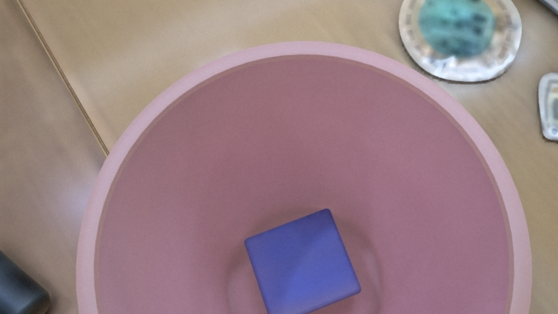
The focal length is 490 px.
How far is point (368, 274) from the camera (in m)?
0.18
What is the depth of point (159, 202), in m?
0.11
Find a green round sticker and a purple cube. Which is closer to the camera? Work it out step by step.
Green round sticker: pixel (479, 42), depth ≈ 24.4 cm
Purple cube: pixel (296, 263), depth ≈ 15.3 cm
Comparison: 15.3 < 24.4
Closer: purple cube
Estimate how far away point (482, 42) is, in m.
0.24
